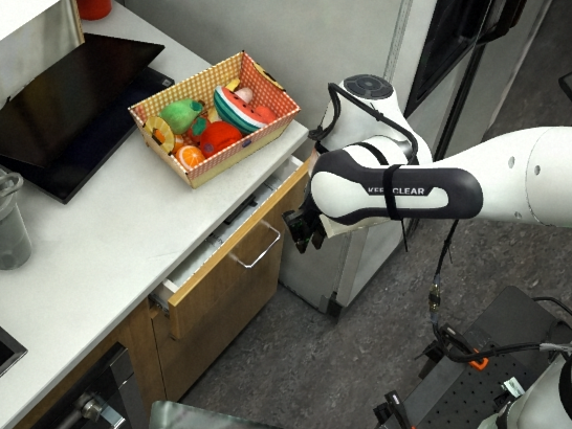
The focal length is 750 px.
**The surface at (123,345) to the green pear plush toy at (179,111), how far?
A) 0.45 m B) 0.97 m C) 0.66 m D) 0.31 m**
A)

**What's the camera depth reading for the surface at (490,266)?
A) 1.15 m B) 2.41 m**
B)

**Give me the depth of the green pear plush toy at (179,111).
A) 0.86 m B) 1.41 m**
B)

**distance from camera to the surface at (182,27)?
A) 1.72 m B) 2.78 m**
A)

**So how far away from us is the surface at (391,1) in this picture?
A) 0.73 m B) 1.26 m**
B)

